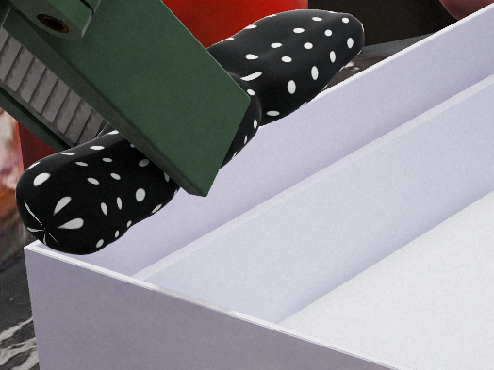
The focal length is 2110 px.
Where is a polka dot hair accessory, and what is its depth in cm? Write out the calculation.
Location: (94, 172)
Opposite edges: (63, 150), (122, 235)
Size in the image = sqrt((122 - 63)^2 + (235 - 150)^2) = 103 px
True size ≈ 2.1 cm
Distance from the camera = focal length * true size / size in the image = 2110 * 2.1 / 103 = 43.0 cm
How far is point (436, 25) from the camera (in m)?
0.751
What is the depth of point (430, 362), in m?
0.538
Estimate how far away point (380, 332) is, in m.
0.556
